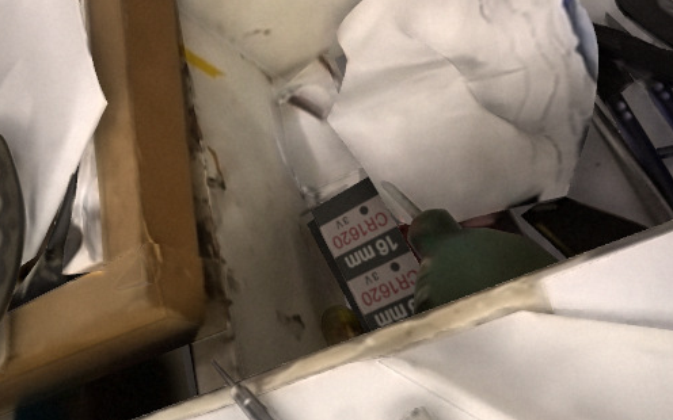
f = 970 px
far object the silver screwdriver @ 253,404 vs the white cloth @ 483,138 - The white cloth
the long thin rod @ 654,189 distance to camera - 34.5 cm
the surface at 277,160 distance to camera - 39.7 cm
the surface at 599,117 camera distance - 36.3 cm
the surface at 440,256 camera depth - 33.6 cm
depth reading for the surface at 567,229 - 34.5 cm
